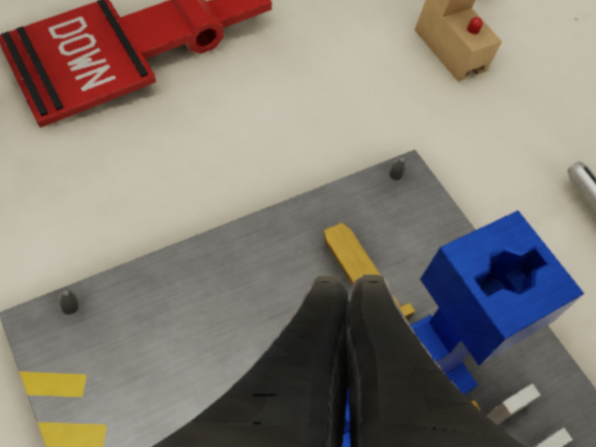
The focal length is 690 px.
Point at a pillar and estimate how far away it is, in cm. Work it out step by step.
Pixel: (478, 292)
Endpoints: (456, 239), (517, 342)
Size in the image = sqrt((517 - 456)^2 + (342 - 239)^2) = 120 px
Actual size: about 4.0 cm
Distance from the camera = focal length * actual size / size in the image = 690 * 4.0 / 120 = 23.0 cm
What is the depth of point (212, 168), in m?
0.356
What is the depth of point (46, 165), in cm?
34.0
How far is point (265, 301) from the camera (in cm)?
30.6
